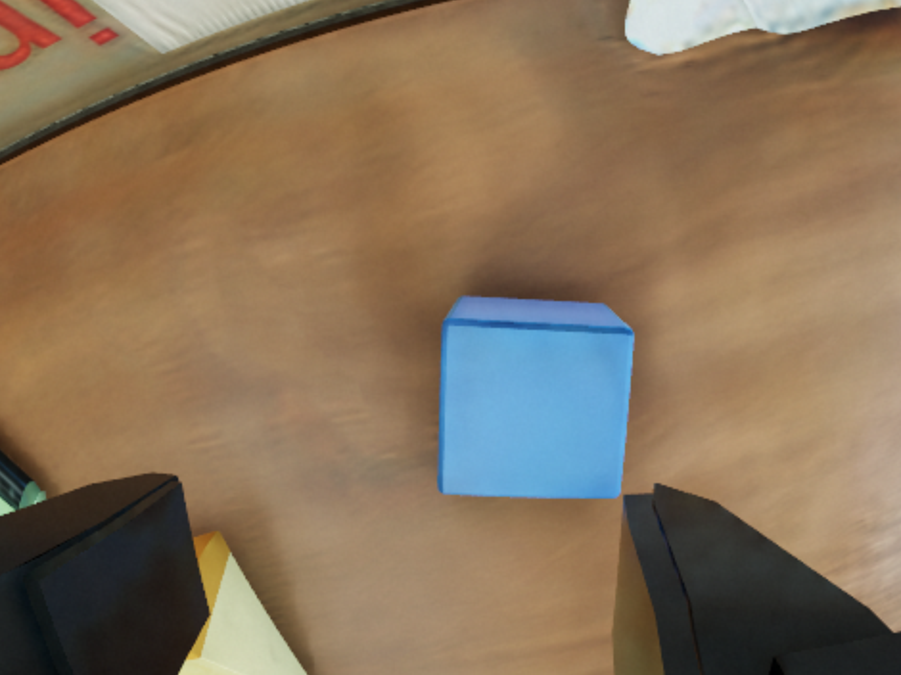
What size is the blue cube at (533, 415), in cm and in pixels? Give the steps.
Physical size ~ 3.4 cm
Endpoints: (529, 496), (539, 301)
Size in the image = sqrt((539 - 529)**2 + (496 - 301)**2) = 195 px
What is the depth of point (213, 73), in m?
0.115
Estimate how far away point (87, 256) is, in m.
0.121
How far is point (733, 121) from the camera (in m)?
0.118
